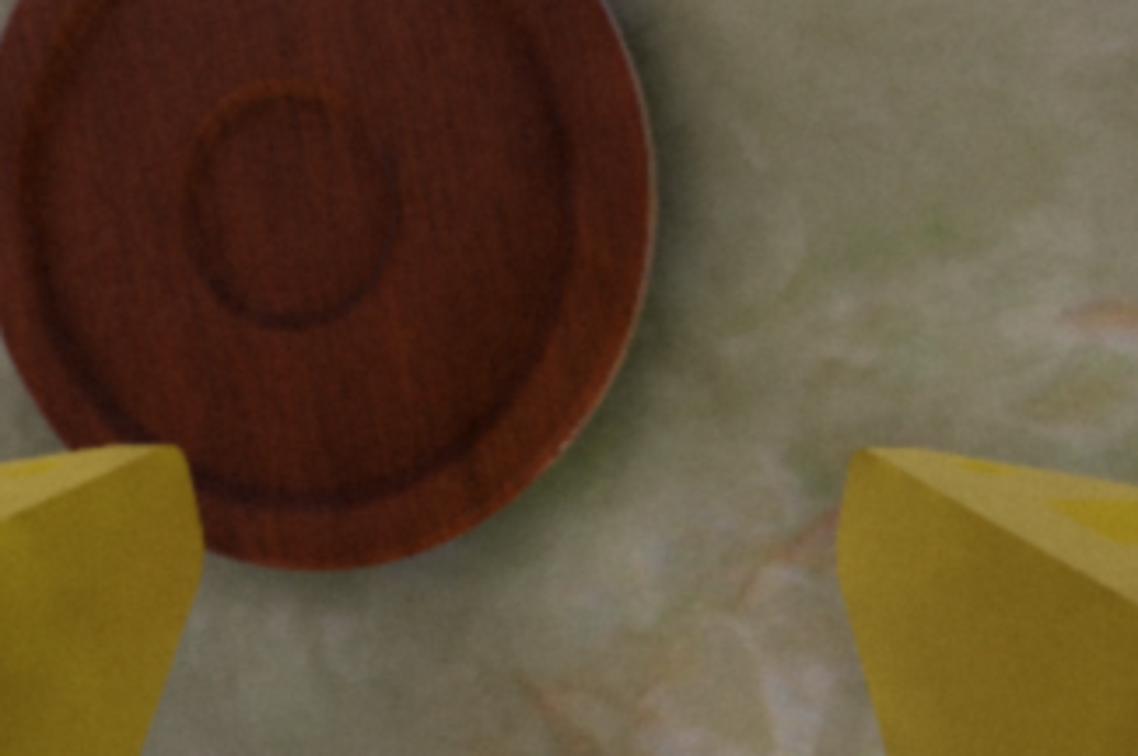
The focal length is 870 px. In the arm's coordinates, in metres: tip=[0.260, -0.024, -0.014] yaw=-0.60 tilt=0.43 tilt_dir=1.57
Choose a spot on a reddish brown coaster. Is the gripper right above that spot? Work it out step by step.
Reddish brown coaster: pixel (421, 113)
Going straight down, the gripper lands at: (613, 407)
Error right in the image: about -0.027 m
Error up in the image: about 0.042 m
Image right, in the arm's axes = (cos(yaw), sin(yaw)) = (cos(-0.60), sin(-0.60)) = (0.825, -0.565)
Image up, in the arm's axes = (-sin(yaw), cos(yaw)) = (0.565, 0.825)
Move = error right * image right + error up * image up = -0.027 * (0.825, -0.565) + 0.042 * (0.565, 0.825) = (0.001, 0.050) m
Target = tip + move = (0.260, -0.024) + (0.001, 0.050) = (0.261, 0.026) m
Length of the move = sqrt(0.001^2 + 0.050^2) = 0.050 m
Lined up (within 0.02 m)? 0.050 >= 0.02, so no
